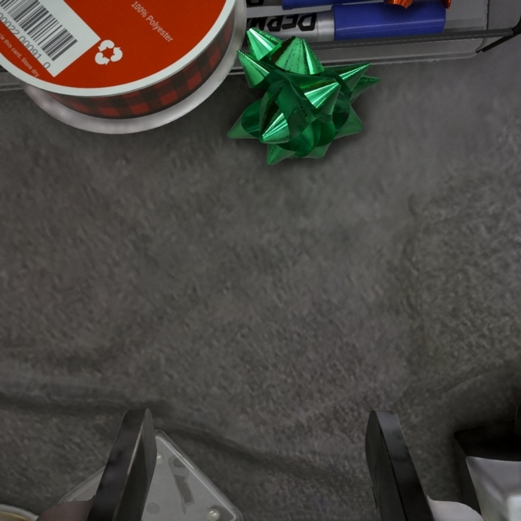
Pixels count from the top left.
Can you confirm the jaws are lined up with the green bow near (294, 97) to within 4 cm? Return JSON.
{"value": false}
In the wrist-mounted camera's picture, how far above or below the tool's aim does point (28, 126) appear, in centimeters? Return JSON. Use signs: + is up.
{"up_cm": 6.8}
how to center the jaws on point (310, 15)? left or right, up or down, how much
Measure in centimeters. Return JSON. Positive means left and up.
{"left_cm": -2.1, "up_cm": 11.6}
